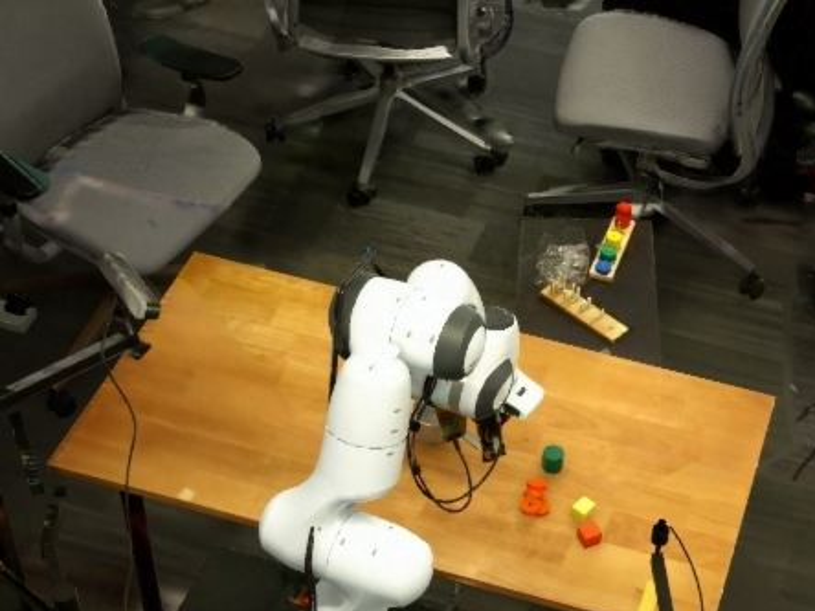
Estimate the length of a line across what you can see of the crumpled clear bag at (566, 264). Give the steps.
True size ≈ 11.1 cm
Edge pixels: (542, 253), (585, 274)
Size in pixels = √((585 − 542)² + (274 − 253)²) = 48 px
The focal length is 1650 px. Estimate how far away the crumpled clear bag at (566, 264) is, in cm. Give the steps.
Distance from the camera = focal length × true size / size in pixels = 1650 × 11.1 / 48 = 381.6 cm
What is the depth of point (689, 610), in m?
2.800
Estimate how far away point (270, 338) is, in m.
3.187
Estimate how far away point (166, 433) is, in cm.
299.9
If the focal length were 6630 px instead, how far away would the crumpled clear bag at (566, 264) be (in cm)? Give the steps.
Distance from the camera = focal length × true size / size in pixels = 6630 × 11.1 / 48 = 1533.2 cm
